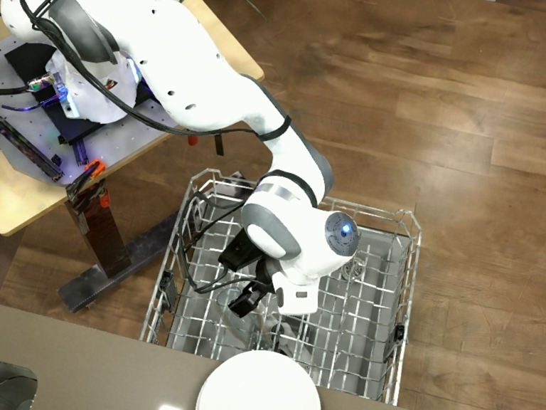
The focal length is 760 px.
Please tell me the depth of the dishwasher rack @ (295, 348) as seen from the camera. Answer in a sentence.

The dishwasher rack @ (295, 348) appears at a camera distance of 1.65 m.

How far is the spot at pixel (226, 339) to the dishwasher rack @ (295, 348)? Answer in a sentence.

The actual distance between the spot at pixel (226, 339) and the dishwasher rack @ (295, 348) is close to 0.48 m.

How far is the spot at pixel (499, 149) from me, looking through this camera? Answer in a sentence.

Relative to the camera, the spot at pixel (499, 149) sits at a depth of 2.58 m.

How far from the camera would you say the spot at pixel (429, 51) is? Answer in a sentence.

The distance between the lens and the spot at pixel (429, 51) is 2.74 m.

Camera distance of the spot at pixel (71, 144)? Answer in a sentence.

The distance from the camera to the spot at pixel (71, 144) is 1.62 m.

